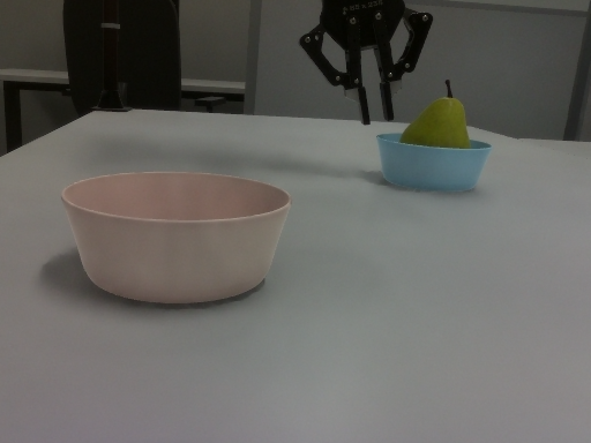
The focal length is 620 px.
depth from camera for pixel <473, 130>
Use millimeters.
Answer:
1285 millimeters.
depth from camera for the blue bowl at <448, 167>
Use millimeters.
Answer:
603 millimeters.
depth from camera for the pink bowl at <210, 260>
Use millimeters.
Answer:
288 millimeters.
